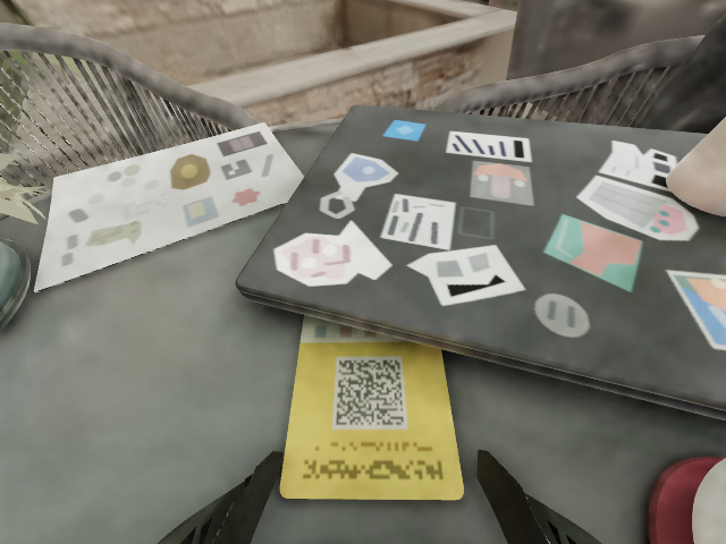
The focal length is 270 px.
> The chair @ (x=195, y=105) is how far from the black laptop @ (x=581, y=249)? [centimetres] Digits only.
56.5
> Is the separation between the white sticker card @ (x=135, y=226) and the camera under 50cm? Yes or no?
Yes.
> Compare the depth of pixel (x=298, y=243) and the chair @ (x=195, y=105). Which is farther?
chair @ (x=195, y=105)
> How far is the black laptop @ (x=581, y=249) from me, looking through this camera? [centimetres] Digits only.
15.9
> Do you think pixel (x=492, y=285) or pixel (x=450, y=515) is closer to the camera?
pixel (x=450, y=515)
